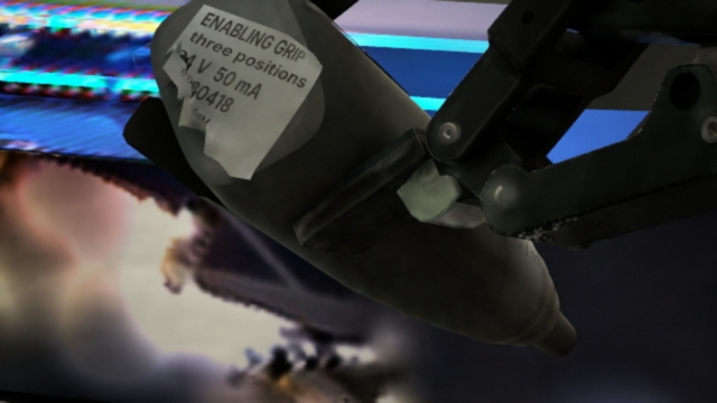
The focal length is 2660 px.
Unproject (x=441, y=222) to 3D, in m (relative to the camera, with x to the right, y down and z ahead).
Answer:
(0.017, 0.004, 0.543)

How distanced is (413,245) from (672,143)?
0.341ft

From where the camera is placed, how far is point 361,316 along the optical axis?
877 millimetres

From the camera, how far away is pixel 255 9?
21.52 inches

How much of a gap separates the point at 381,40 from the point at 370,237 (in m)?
0.356

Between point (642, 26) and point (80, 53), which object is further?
point (80, 53)

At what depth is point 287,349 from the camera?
2.916 feet

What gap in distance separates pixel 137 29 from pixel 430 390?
17.2 centimetres

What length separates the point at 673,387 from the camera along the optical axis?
0.850 meters

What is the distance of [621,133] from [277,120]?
393 millimetres

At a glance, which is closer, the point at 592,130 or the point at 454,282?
the point at 454,282

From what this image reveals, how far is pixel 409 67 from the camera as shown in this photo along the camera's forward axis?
0.919m

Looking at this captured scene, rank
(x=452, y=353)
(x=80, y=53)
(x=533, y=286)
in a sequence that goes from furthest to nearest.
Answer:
(x=80, y=53) > (x=452, y=353) > (x=533, y=286)

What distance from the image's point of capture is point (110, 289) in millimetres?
903

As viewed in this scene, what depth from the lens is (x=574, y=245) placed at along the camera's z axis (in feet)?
1.767

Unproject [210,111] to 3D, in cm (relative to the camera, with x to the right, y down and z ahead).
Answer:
(-3.0, -1.8, 54.3)

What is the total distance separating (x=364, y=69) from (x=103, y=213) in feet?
1.107

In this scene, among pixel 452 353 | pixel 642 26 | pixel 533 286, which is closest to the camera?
pixel 642 26

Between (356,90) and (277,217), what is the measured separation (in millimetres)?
31

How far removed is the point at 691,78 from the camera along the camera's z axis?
505mm

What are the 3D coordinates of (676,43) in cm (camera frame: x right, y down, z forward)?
(6.3, -3.1, 52.6)

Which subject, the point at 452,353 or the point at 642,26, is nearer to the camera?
the point at 642,26

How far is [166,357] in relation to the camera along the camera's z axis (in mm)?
904
